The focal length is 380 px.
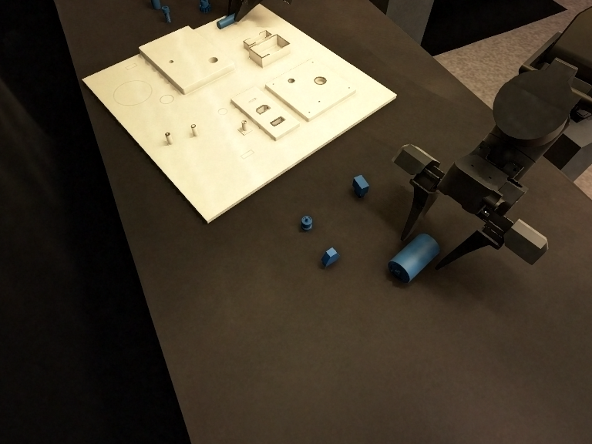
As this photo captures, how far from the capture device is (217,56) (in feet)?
2.178

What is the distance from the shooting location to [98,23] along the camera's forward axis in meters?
0.753

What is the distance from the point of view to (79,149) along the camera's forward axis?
1690 millimetres

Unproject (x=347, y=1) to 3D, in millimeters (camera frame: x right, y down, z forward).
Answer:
(109, -468, 799)

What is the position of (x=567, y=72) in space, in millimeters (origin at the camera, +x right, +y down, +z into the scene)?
(216, -119, 299)

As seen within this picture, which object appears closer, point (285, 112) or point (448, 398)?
point (448, 398)

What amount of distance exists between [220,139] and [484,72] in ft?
6.419

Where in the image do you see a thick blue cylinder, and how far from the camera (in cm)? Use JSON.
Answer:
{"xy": [419, 257], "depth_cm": 44.5}

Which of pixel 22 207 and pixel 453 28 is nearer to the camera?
pixel 22 207

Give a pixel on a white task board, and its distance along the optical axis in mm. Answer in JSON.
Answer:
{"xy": [229, 130], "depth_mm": 587}

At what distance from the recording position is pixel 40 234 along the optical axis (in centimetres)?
115.2

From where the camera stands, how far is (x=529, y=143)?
338 millimetres

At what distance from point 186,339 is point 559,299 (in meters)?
0.442

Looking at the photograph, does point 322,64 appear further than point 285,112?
Yes

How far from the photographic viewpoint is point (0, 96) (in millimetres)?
1308

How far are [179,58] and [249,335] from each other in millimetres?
500

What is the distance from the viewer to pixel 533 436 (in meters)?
0.375

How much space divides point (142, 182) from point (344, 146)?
304 mm

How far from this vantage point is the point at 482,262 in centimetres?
47.7
